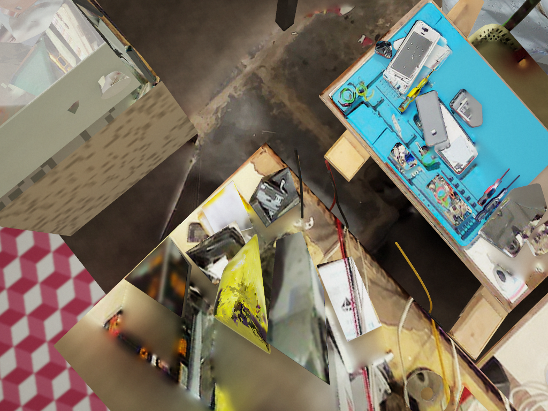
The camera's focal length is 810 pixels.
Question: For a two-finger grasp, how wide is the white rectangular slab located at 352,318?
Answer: 0.08 meters

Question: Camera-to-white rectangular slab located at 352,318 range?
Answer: 1.65 meters

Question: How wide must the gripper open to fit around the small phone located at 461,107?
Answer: 0.05 meters

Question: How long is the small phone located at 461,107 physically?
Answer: 0.08 meters

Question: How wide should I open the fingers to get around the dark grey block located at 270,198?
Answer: 0.10 meters

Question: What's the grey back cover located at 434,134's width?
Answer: 0.05 meters

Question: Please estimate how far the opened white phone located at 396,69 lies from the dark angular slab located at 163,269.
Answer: 0.66 meters

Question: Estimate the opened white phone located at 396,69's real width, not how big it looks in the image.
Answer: 0.07 meters

